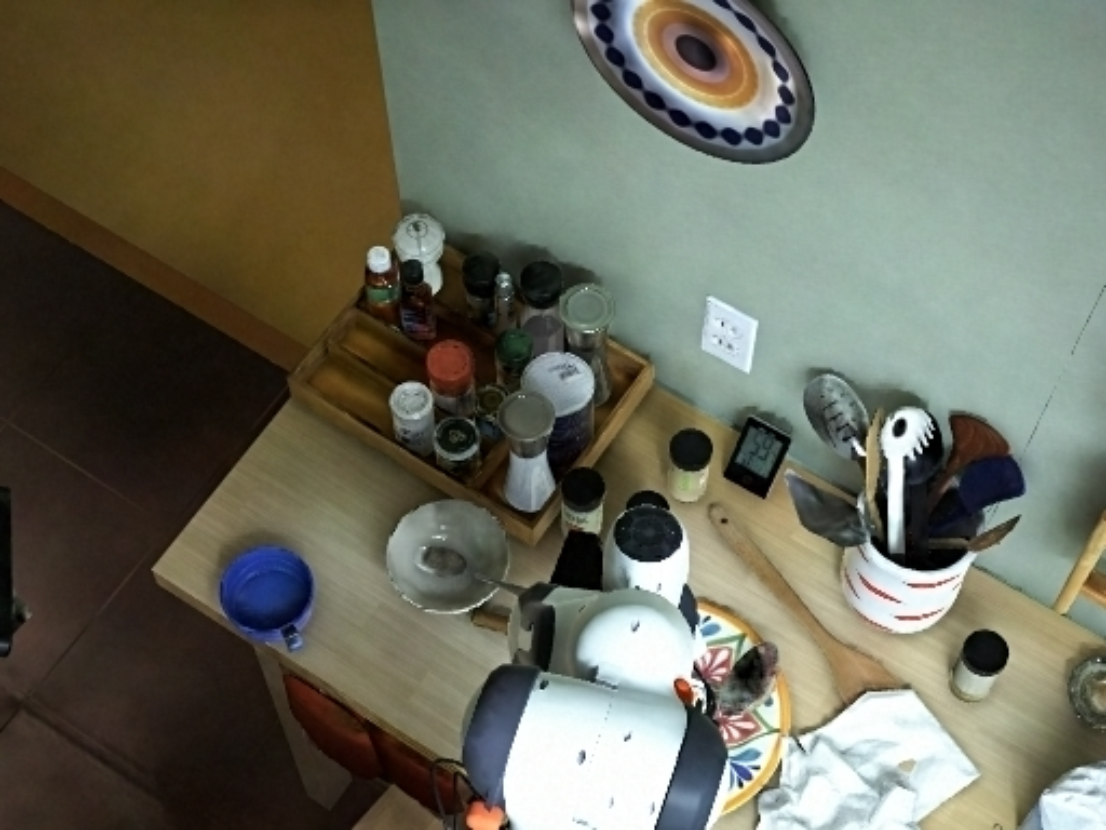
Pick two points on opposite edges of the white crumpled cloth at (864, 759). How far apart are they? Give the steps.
Physical span ≈ 21.1 cm
Endpoints: (781, 759), (969, 759)
Apparent span = 969 - 781 = 188 px
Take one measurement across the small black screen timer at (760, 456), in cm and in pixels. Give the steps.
Physical span ≈ 5.8 cm
Endpoints: (737, 446), (781, 466)
Apparent span = √((781 - 737)² + (466 - 446)²) = 48 px
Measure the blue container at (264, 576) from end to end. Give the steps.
Physical span ≈ 11.0 cm
Endpoints: (253, 639), (283, 549)
Apparent span = √((283 - 253)² + (639 - 549)²) = 95 px
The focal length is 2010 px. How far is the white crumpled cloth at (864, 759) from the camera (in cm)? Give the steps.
Depth = focal length · physical span / apparent span = 2010 · 21.1 / 188 = 225.6 cm
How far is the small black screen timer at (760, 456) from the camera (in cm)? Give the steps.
Depth = focal length · physical span / apparent span = 2010 · 5.8 / 48 = 242.9 cm
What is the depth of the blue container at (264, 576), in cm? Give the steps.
Depth = focal length · physical span / apparent span = 2010 · 11.0 / 95 = 232.7 cm
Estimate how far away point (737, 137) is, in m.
1.912
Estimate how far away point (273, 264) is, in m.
3.653
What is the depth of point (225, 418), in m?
3.507
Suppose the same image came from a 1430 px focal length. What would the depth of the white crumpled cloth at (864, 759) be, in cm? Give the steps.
Depth = focal length · physical span / apparent span = 1430 · 21.1 / 188 = 160.5 cm
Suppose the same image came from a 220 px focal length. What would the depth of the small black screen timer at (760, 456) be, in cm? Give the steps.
Depth = focal length · physical span / apparent span = 220 · 5.8 / 48 = 26.6 cm
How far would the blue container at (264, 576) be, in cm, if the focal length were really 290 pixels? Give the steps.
Depth = focal length · physical span / apparent span = 290 · 11.0 / 95 = 33.6 cm
